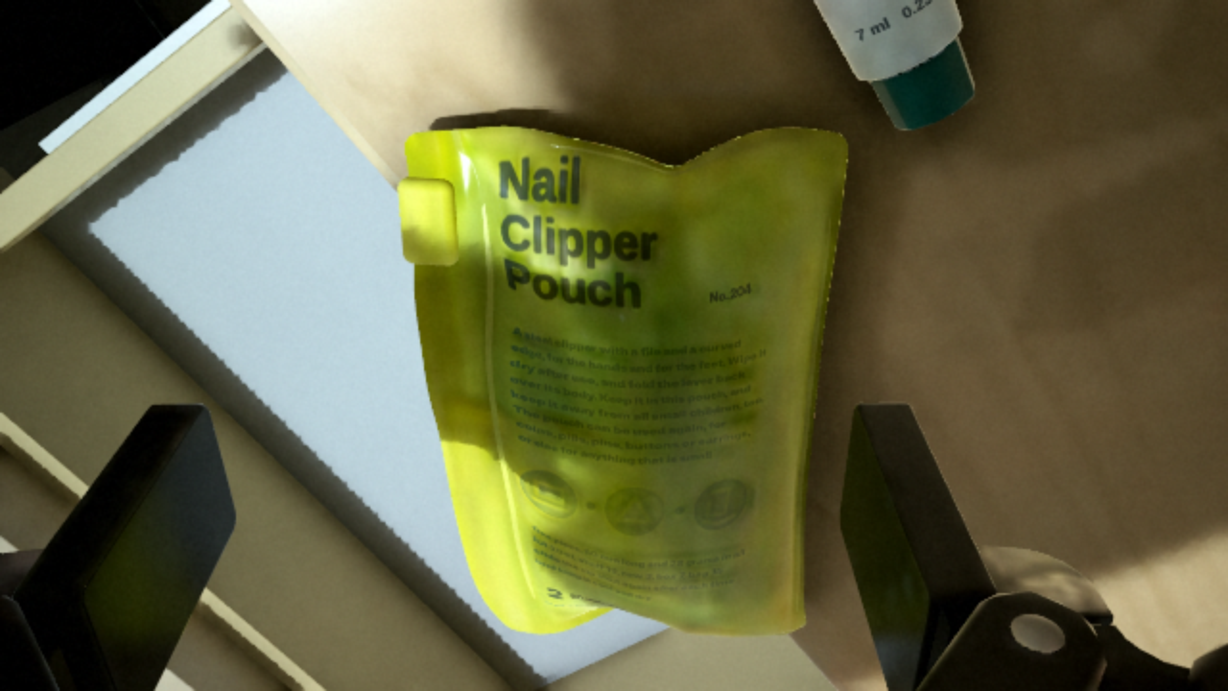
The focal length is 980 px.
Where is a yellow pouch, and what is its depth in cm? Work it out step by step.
Pixel: (685, 511)
Opposite edges: (425, 381), (816, 381)
Size in pixels = 816 − 425 = 391 px
Actual size ≈ 6.0 cm
Depth = focal length × actual size / size in pixels = 980 × 6.0 / 391 = 15.0 cm
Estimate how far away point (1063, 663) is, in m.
0.087
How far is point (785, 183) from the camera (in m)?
0.132
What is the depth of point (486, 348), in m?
0.146
